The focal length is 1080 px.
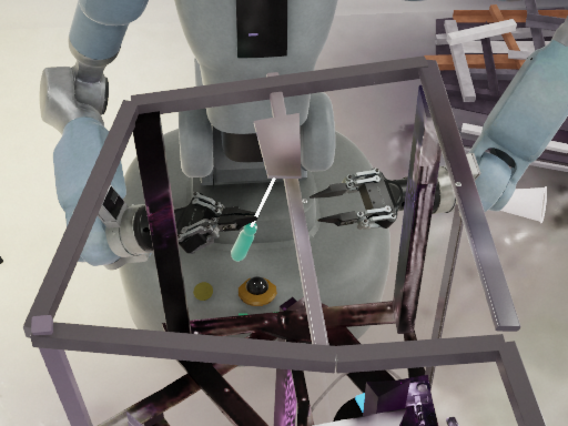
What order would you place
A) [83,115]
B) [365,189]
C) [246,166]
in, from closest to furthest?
[365,189], [83,115], [246,166]

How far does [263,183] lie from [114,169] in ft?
3.135

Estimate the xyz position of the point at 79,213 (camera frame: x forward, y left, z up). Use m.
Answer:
(1.137, 0.215, -0.001)

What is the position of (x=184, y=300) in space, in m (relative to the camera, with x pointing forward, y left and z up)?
(1.538, 0.141, -0.124)

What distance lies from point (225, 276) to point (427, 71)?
89.2 cm

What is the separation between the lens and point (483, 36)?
9.601 feet

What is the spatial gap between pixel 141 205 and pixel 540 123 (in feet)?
2.071

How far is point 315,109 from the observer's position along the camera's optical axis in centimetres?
188.8

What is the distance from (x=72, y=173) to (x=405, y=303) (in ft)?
1.897

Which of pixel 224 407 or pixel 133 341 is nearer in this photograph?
pixel 133 341

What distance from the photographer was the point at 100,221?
1.643 metres

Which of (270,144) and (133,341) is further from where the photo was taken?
(270,144)

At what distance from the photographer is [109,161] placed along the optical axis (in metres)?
1.186

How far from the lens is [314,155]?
74.66 inches

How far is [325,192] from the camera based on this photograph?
1.631 m

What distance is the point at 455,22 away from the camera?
2.978 meters

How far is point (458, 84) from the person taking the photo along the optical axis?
2.868 m
